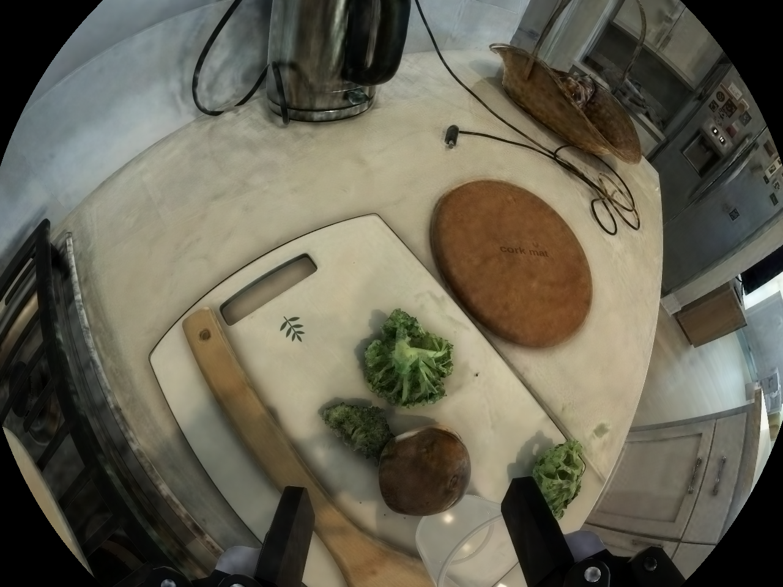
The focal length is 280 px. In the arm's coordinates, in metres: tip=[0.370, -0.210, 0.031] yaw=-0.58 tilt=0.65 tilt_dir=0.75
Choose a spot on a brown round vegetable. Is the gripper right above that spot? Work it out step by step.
Brown round vegetable: pixel (418, 479)
Where the gripper would land: (389, 470)
Gap right in the image ≈ 0.012 m
Gap up in the image ≈ -0.003 m
Image right, in the arm's axes = (cos(yaw), sin(yaw)) = (cos(-0.58), sin(-0.58)) = (0.836, -0.548)
Image up, in the arm's axes = (-sin(yaw), cos(yaw)) = (0.548, 0.836)
Move = gap right · image right + gap up · image up = 0.012 · (0.836, -0.548) + (-0.003) · (0.548, 0.836) = (0.008, -0.009) m
New position = tip + move = (0.370, -0.210) + (0.008, -0.009) = (0.378, -0.219) m
Length of the move = √(0.008² + (-0.009)²) = 0.012 m
Lined up (within 0.02 m)? 0.012 < 0.02, so yes
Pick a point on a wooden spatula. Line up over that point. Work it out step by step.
Wooden spatula: pixel (396, 564)
Where the gripper would land: (389, 470)
Gap right in the image ≈ 0.010 m
Gap up in the image ≈ -0.076 m
Image right, in the arm's axes = (cos(yaw), sin(yaw)) = (cos(-0.58), sin(-0.58)) = (0.836, -0.548)
Image up, in the arm's axes = (-sin(yaw), cos(yaw)) = (0.548, 0.836)
Move = gap right · image right + gap up · image up = 0.010 · (0.836, -0.548) + (-0.076) · (0.548, 0.836) = (-0.033, -0.069) m
New position = tip + move = (0.370, -0.210) + (-0.033, -0.069) = (0.337, -0.279) m
Length of the move = √((-0.033)² + (-0.069)²) = 0.076 m
Lined up before moving (within 0.02 m)? 0.076 ≥ 0.02, so no
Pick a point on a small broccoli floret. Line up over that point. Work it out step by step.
Small broccoli floret: pixel (346, 417)
Where the gripper would land: (389, 470)
Gap right in the image ≈ -0.021 m
Gap up in the image ≈ 0.027 m
Image right, in the arm's axes = (cos(yaw), sin(yaw)) = (cos(-0.58), sin(-0.58)) = (0.836, -0.548)
Image up, in the arm's axes = (-sin(yaw), cos(yaw)) = (0.548, 0.836)
Move = gap right · image right + gap up · image up = -0.021 · (0.836, -0.548) + 0.027 · (0.548, 0.836) = (-0.003, 0.034) m
New position = tip + move = (0.370, -0.210) + (-0.003, 0.034) = (0.367, -0.176) m
Length of the move = √((-0.003)² + 0.034²) = 0.034 m
Lined up before moving (within 0.02 m)? 0.034 ≥ 0.02, so no
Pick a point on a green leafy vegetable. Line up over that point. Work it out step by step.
Green leafy vegetable: pixel (399, 374)
Where the gripper would land: (389, 470)
Gap right in the image ≈ 0.008 m
Gap up in the image ≈ 0.052 m
Image right, in the arm's axes = (cos(yaw), sin(yaw)) = (cos(-0.58), sin(-0.58)) = (0.836, -0.548)
Image up, in the arm's axes = (-sin(yaw), cos(yaw)) = (0.548, 0.836)
Move = gap right · image right + gap up · image up = 0.008 · (0.836, -0.548) + 0.052 · (0.548, 0.836) = (0.035, 0.039) m
New position = tip + move = (0.370, -0.210) + (0.035, 0.039) = (0.405, -0.171) m
Length of the move = √(0.035² + 0.039²) = 0.052 m
Lined up before moving (within 0.02 m)? 0.052 ≥ 0.02, so no
